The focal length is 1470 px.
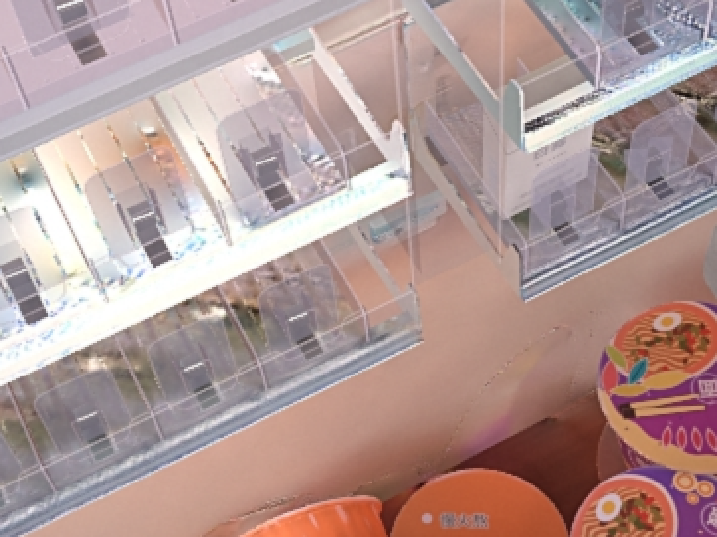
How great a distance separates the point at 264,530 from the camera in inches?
43.48

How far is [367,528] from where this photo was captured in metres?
1.13

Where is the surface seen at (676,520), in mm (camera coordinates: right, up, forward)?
(213, -168, 1000)

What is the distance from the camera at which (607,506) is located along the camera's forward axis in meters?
1.01

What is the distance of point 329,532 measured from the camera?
1109 mm

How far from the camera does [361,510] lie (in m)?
1.14

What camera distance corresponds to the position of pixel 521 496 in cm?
113.1

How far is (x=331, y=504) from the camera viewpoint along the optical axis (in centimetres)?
111.4

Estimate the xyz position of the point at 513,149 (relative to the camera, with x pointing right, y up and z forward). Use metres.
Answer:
(0.080, 0.061, 0.760)

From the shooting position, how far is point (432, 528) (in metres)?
1.12

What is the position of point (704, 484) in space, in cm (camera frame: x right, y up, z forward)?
(23.4, -14.6, 101.2)

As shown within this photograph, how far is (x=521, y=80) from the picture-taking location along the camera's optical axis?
0.75 m
